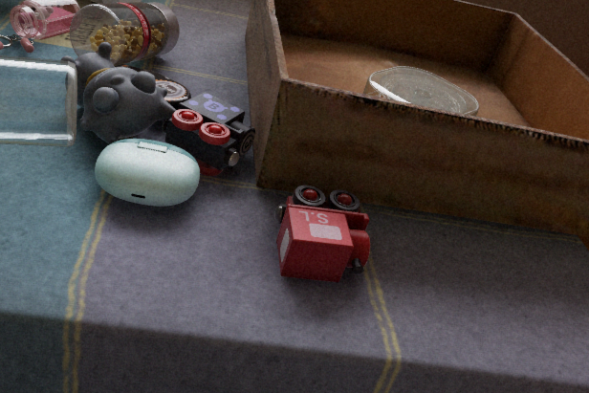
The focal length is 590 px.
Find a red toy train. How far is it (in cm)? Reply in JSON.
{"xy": [301, 244], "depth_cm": 29.4}
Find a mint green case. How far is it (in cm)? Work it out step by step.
Position in the image: (118, 168)
Edges: (96, 162), (198, 182)
Size in pixels = √((198 - 96)² + (182 - 162)²) = 104 px
True size ≈ 5.8 cm
Distance from the camera = focal length · true size / size in pixels = 590 · 5.8 / 104 = 32.9 cm
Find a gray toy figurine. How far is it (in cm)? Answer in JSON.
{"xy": [109, 112], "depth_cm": 35.4}
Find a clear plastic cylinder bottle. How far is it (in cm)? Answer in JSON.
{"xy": [20, 88], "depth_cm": 32.5}
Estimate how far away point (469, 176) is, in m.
0.36
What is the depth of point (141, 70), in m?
0.43
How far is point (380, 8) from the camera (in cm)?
54.1
